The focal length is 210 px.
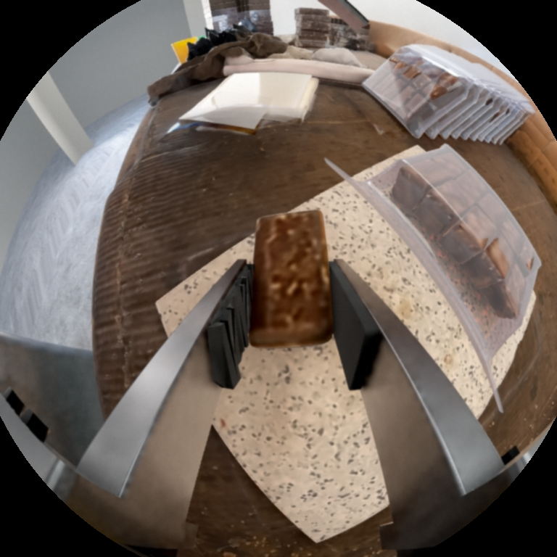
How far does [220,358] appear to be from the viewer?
0.143 feet

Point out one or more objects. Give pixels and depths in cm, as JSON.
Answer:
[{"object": "pale pink roll", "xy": [356, 73], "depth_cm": 24.1}, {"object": "pale rounded mound", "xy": [321, 56], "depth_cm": 24.3}, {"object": "brown cloth", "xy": [263, 46], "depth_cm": 25.9}, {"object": "brown block", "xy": [289, 291], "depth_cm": 7.5}, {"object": "clear plastic packaging", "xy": [424, 86], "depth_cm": 15.5}]

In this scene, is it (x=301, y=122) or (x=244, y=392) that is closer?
(x=244, y=392)

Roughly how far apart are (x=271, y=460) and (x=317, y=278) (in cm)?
10.8

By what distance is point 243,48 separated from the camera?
252 millimetres

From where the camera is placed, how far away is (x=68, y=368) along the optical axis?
136mm

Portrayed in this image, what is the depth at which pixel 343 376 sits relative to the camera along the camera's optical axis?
11.0 cm

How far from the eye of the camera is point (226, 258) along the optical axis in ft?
0.45

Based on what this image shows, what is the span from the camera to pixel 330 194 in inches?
6.21

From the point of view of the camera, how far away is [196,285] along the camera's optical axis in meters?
0.13

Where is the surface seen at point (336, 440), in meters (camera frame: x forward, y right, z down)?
(0.095, 0.033, 0.093)

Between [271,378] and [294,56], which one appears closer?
[271,378]

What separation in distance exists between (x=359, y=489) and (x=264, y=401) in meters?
0.09

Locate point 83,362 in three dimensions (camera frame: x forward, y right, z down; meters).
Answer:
(0.163, -0.228, 0.099)

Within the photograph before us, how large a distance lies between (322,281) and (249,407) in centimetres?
8.4

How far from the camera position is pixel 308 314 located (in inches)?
2.78

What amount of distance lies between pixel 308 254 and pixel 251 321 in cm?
3.2

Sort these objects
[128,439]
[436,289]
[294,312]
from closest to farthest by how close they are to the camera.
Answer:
[128,439]
[294,312]
[436,289]
